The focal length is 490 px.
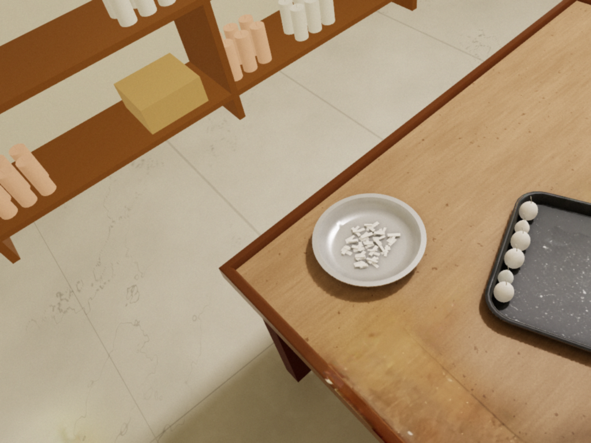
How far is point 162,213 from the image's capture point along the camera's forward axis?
1.812 m

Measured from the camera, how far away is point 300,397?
4.356ft

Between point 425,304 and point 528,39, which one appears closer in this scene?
point 425,304

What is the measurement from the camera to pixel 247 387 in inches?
53.84

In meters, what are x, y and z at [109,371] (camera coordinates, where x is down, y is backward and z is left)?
(0.444, -1.463, 0.550)

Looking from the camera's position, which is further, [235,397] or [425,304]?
[235,397]

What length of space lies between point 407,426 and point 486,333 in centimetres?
20.1

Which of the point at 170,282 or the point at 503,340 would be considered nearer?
the point at 503,340

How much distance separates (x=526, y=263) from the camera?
0.867 m

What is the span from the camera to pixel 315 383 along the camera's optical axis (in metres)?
1.344

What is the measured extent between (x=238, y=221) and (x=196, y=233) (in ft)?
0.504

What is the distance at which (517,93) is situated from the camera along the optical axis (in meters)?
1.132

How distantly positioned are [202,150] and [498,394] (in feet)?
4.968

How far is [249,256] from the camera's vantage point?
0.970m

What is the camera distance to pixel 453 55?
2096 mm

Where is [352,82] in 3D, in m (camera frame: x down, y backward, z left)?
(-0.588, -2.092, -0.243)

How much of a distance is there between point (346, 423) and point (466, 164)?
71.9cm
